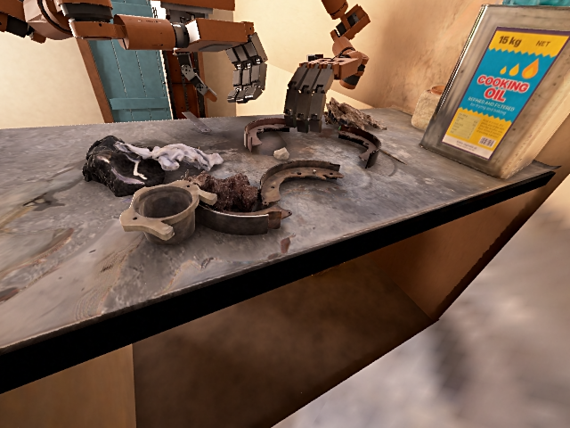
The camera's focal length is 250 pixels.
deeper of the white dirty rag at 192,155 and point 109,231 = The white dirty rag at 192,155.
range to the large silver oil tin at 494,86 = 58.0 centimetres.
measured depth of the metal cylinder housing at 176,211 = 38.7 centimetres.
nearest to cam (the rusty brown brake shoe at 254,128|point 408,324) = The rusty brown brake shoe at 254,128.
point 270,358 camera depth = 99.1 centimetres.
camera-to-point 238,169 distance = 53.9 centimetres.
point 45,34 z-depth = 48.5 centimetres.
